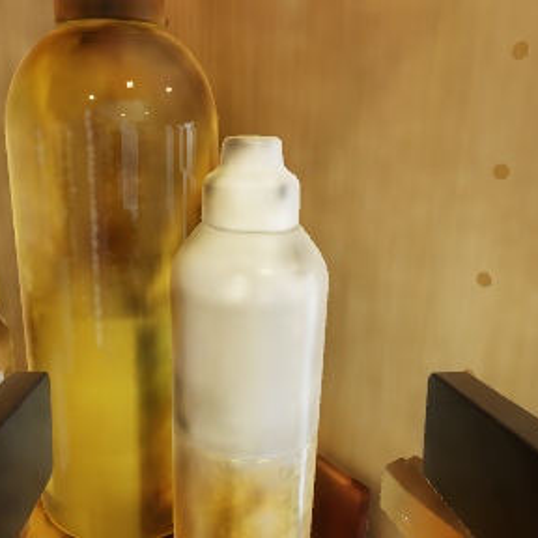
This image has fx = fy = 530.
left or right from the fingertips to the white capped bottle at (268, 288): right
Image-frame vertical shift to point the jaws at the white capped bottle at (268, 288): up
